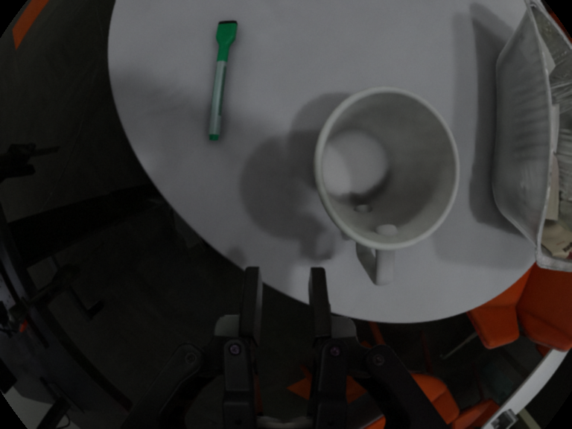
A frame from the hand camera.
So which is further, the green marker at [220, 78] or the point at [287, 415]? The point at [287, 415] is further away.
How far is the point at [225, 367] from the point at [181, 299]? Roughly 116.3 cm in a straight line.
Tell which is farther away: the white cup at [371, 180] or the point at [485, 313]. The point at [485, 313] lies farther out.
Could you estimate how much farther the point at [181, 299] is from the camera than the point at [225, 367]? About 97.5 cm further away.
